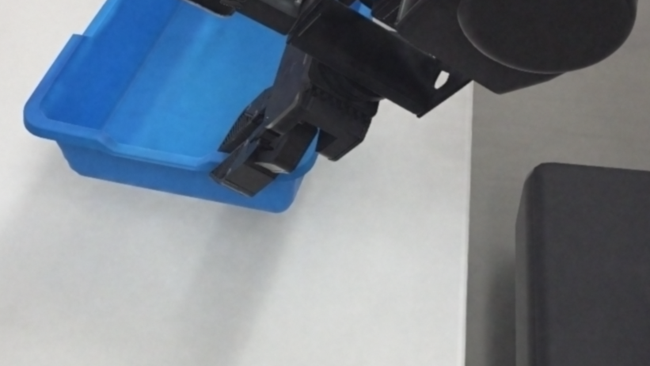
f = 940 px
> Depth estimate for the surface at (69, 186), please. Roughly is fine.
Roughly 0.9 metres from the viewpoint.
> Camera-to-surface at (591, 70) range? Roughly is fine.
It's 2.2 metres away.
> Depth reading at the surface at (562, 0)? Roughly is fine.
About 0.4 metres from the camera.
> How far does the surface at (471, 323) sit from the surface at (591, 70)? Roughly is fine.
approx 0.8 metres
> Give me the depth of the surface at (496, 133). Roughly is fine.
2.1 metres.
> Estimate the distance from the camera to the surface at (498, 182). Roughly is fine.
That's 2.0 metres.
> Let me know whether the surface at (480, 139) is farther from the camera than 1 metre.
Yes.
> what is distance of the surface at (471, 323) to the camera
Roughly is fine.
Close to 1.7 metres.
